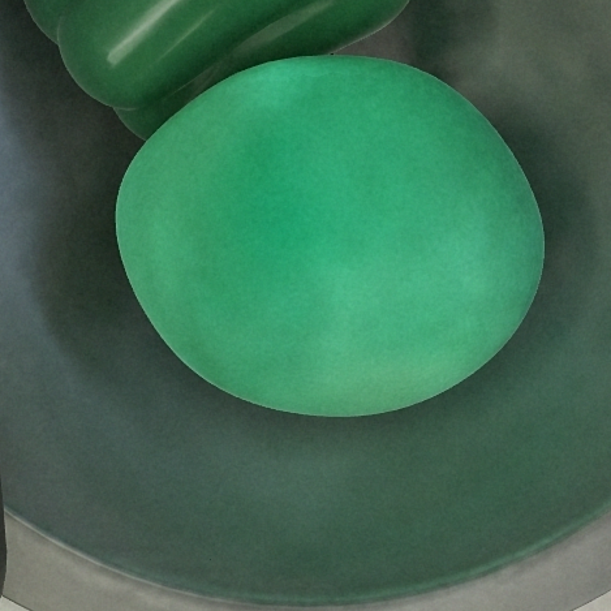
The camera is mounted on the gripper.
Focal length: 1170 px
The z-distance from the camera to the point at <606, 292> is 20.6 cm.
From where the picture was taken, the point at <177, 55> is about 17.4 cm away.
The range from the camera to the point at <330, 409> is 18.3 cm.
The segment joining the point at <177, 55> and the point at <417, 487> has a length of 8.2 cm.
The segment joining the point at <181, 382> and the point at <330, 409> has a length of 3.9 cm.
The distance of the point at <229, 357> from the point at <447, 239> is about 3.6 cm.
